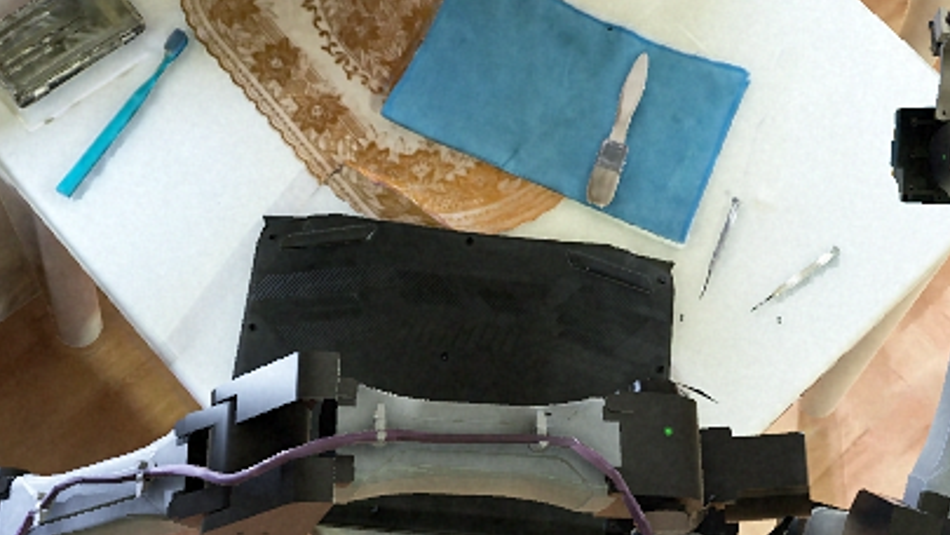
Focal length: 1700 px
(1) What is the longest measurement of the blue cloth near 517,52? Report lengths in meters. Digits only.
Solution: 0.30
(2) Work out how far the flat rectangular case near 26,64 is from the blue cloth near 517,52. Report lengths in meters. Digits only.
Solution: 0.43
